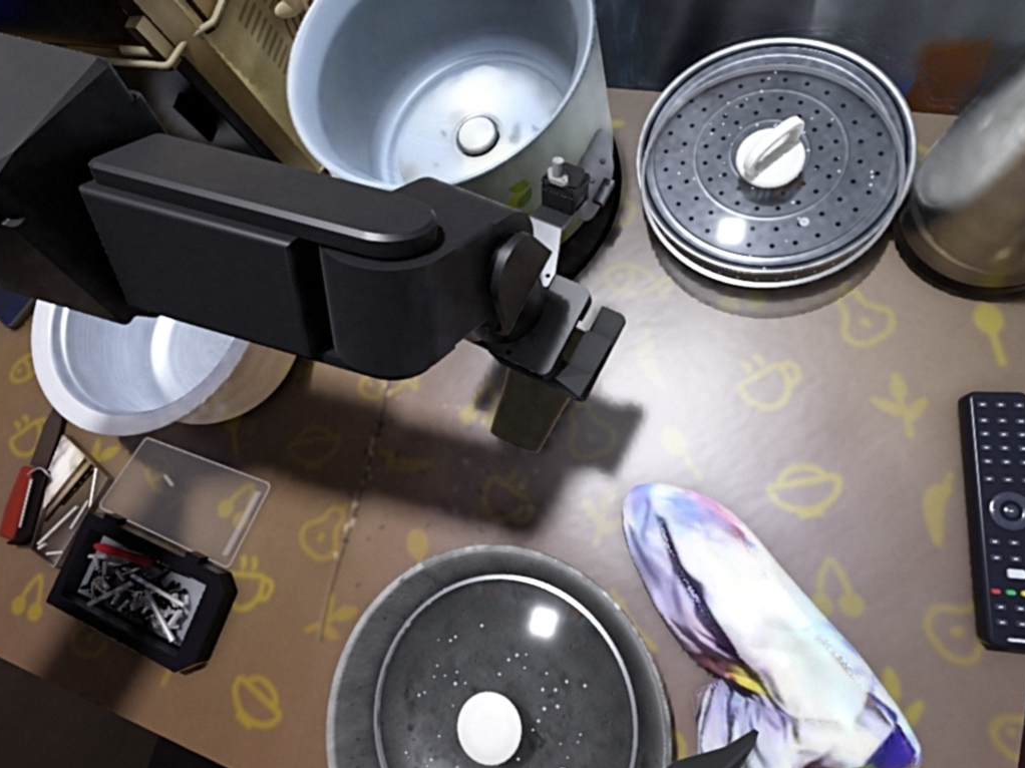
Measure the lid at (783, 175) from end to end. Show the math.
Actual size: about 22.2 cm
Edge pixels: (640, 175), (904, 175)
Size in the image = 904 - 640 = 264 px
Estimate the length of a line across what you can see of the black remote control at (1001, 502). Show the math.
Actual size: about 19.5 cm
Edge pixels: (989, 392), (1017, 648)
Size in the image = sqrt((1017 - 989)^2 + (648 - 392)^2) = 258 px
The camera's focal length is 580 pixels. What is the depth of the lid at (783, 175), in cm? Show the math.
Distance from the camera = focal length * actual size / size in the image = 580 * 22.2 / 264 = 48.8 cm
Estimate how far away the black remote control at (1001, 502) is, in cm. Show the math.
Distance from the camera = focal length * actual size / size in the image = 580 * 19.5 / 258 = 43.8 cm
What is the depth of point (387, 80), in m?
0.564
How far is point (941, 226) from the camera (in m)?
0.466
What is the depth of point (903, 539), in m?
0.481
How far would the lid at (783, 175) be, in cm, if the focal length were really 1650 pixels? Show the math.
Distance from the camera = focal length * actual size / size in the image = 1650 * 22.2 / 264 = 138.8 cm
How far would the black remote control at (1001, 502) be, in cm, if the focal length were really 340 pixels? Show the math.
Distance from the camera = focal length * actual size / size in the image = 340 * 19.5 / 258 = 25.7 cm
